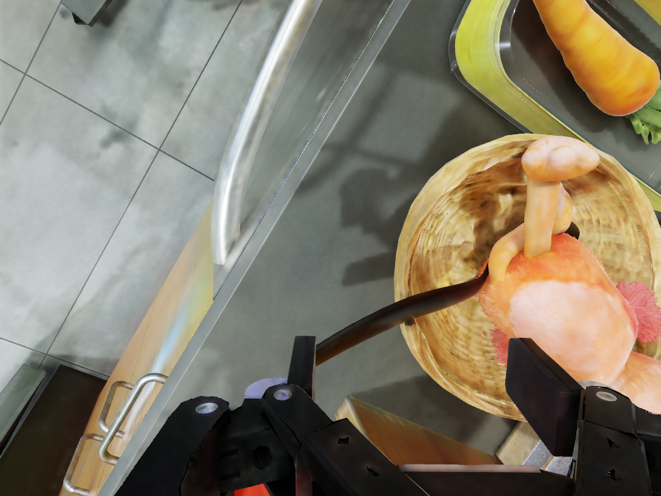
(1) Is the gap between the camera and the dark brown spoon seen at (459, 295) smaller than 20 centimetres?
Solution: Nope.
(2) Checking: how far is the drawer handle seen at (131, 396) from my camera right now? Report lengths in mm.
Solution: The drawer handle seen at (131, 396) sits about 404 millimetres away.
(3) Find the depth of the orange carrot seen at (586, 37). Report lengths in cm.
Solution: The depth is 26.4 centimetres.
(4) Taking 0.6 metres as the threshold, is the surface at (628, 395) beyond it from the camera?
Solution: Nope.
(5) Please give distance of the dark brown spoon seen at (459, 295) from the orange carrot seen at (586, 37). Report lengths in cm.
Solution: I'd say 17.2 centimetres.
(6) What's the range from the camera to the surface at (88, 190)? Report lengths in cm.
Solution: 103.4 centimetres, roughly.
